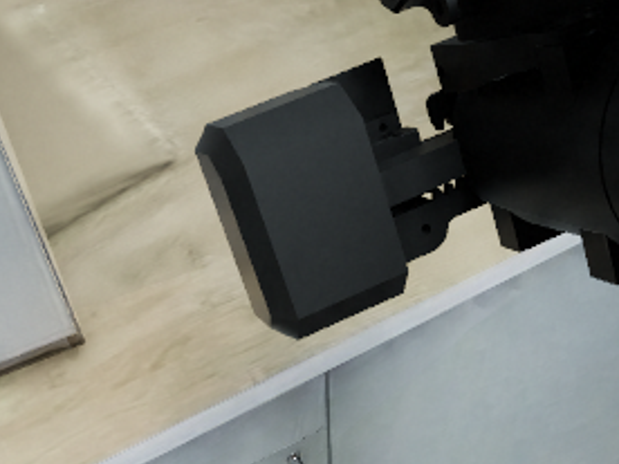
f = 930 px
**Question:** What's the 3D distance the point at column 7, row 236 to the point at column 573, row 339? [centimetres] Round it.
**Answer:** Looks like 61cm.

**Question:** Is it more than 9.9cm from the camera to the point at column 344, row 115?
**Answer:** Yes

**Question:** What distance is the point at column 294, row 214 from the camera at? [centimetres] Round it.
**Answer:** 24cm from the camera.

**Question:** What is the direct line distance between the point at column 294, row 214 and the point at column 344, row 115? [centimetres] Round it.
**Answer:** Best guess: 3cm.

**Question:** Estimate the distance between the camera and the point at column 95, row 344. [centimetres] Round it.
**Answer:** The point at column 95, row 344 sits about 66cm away.

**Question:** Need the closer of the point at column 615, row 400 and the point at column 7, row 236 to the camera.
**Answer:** Looks like the point at column 7, row 236.

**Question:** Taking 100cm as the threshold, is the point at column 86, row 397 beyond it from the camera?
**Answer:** No

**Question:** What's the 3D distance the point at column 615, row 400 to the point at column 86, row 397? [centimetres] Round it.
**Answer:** roughly 75cm

